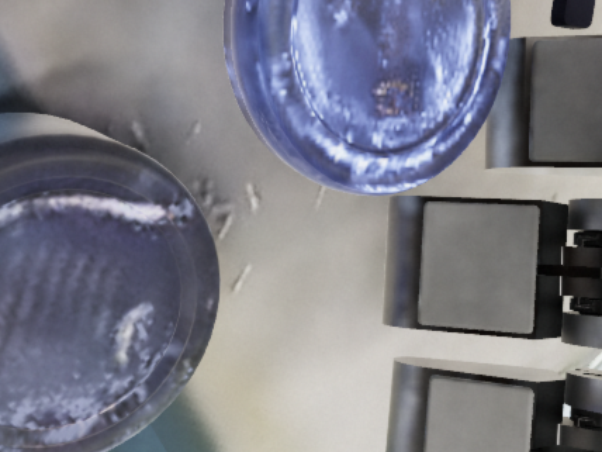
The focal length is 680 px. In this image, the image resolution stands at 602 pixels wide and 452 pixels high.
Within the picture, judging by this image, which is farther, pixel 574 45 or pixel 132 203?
pixel 574 45

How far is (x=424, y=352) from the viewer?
23.1 cm

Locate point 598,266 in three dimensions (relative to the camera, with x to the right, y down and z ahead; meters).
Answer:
(0.062, 0.009, 0.145)

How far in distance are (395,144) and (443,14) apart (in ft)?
0.092

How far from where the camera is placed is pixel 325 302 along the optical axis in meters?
0.200

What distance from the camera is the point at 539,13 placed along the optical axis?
0.717 feet

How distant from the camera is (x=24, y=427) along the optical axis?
4.79 inches

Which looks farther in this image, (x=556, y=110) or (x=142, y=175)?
(x=556, y=110)

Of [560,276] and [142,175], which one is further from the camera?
[560,276]

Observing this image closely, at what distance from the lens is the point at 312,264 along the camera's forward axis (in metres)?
0.193

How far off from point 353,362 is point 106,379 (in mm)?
101

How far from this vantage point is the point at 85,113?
0.146 m

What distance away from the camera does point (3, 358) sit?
0.116 meters

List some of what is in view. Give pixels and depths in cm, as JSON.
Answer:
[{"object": "short dark cylinder", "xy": [89, 310], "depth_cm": 12.3}]

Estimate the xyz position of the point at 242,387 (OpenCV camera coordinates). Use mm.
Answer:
(-16, 46, 191)

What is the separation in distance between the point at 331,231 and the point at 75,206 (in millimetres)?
91

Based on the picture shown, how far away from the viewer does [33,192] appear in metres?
0.112

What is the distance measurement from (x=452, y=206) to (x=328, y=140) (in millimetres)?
31
